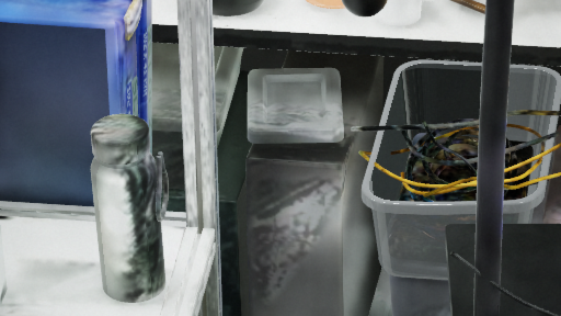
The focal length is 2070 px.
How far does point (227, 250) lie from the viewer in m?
3.184

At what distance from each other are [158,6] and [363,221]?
58.2 cm

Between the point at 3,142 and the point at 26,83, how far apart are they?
10.4 centimetres

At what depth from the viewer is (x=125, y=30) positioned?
2.631 metres

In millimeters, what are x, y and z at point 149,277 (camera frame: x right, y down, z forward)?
(-162, 147, 2567)

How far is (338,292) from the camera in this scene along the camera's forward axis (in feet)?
10.472

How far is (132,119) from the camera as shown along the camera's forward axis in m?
2.502

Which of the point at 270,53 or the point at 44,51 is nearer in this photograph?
the point at 44,51

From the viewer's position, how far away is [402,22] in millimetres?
2904

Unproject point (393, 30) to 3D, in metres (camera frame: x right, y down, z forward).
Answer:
(0.159, -0.179, 2.901)

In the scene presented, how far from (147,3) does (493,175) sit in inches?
27.25

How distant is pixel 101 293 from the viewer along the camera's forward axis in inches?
102.26

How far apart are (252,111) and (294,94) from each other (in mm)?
90

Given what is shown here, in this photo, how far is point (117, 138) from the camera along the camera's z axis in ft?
8.085

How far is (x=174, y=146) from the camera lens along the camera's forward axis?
3103 mm

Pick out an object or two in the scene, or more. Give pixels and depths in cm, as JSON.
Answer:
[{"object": "flask", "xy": [135, 204], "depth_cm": 250.1}]

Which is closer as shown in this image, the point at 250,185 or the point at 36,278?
the point at 36,278

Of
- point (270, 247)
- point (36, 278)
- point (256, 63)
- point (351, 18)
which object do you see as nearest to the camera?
point (36, 278)
